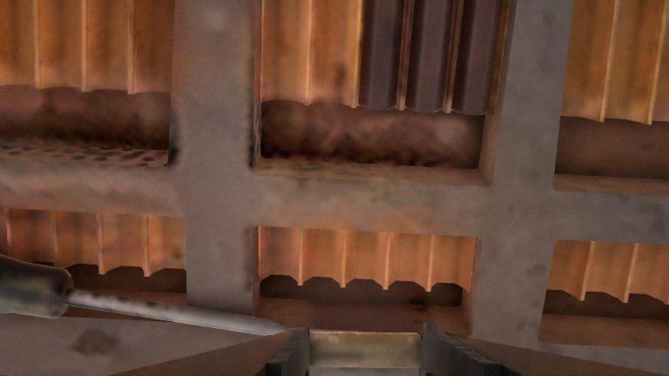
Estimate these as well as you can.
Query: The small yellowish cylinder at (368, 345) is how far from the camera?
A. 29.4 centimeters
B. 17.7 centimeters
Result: B
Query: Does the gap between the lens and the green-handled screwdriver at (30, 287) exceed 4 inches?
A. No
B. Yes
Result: B
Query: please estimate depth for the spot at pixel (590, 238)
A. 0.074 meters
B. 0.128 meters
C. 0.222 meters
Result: C
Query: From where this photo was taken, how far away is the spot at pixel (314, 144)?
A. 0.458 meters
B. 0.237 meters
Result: B
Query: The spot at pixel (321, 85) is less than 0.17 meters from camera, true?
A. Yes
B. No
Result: B
